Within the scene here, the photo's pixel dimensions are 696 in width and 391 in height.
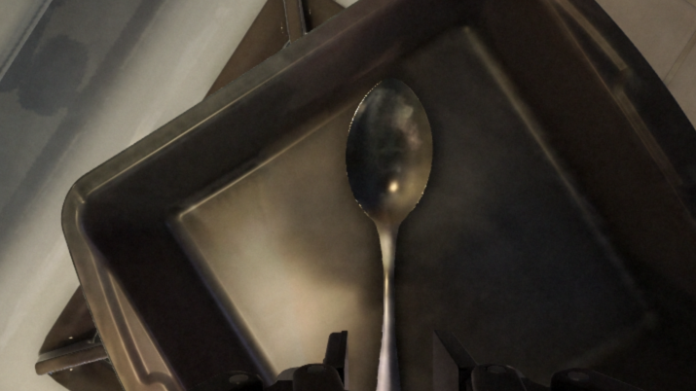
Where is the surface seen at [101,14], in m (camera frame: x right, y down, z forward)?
(-0.116, -0.086, 0.204)

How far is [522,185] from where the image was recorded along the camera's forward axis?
21.1cm

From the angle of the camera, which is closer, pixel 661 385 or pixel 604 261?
pixel 661 385

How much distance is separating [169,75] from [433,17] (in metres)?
0.148

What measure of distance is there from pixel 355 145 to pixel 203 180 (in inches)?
2.90

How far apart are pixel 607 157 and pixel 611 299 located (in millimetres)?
75

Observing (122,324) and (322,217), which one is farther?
(322,217)

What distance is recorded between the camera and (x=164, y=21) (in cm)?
23.2

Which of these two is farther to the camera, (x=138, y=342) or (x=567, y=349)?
(x=567, y=349)

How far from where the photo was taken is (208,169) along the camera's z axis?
19.8 cm

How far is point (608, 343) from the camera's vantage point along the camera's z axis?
0.211m

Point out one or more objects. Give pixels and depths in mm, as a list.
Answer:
- silver spoon (400, 157): 203 mm

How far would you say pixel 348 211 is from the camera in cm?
21.3

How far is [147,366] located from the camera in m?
0.168

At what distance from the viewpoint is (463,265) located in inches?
8.31

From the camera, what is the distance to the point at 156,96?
9.57 inches

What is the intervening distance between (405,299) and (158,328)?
111 mm

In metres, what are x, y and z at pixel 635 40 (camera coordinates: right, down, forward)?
(0.160, -0.087, 0.238)
